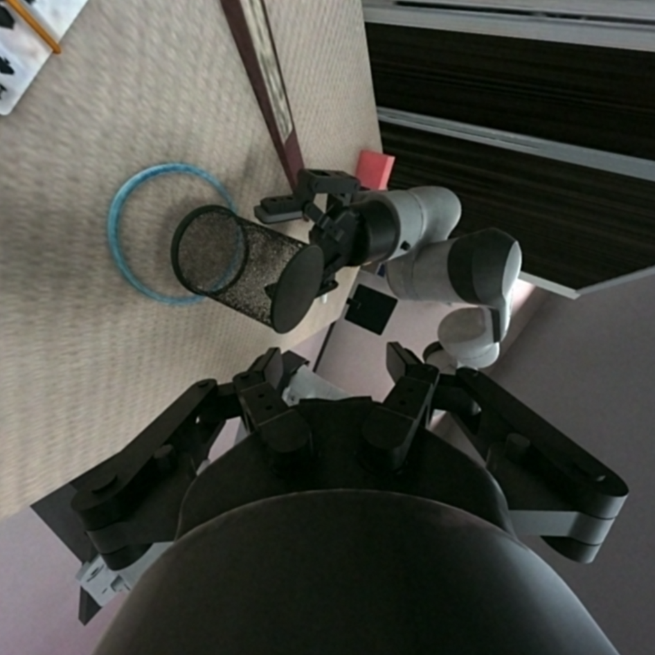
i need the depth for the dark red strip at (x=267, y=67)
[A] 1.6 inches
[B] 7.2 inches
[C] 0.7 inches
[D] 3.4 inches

[B] 7.2 inches

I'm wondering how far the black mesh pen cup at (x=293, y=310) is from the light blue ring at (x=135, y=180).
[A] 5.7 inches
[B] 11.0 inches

[A] 5.7 inches

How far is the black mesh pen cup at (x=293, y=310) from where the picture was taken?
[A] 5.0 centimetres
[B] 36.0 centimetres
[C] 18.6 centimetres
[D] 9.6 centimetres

[C] 18.6 centimetres

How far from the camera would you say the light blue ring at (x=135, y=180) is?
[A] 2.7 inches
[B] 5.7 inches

[B] 5.7 inches

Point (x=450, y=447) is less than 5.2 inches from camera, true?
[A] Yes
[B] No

[A] Yes

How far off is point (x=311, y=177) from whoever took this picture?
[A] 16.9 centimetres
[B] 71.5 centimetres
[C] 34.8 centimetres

[A] 16.9 centimetres

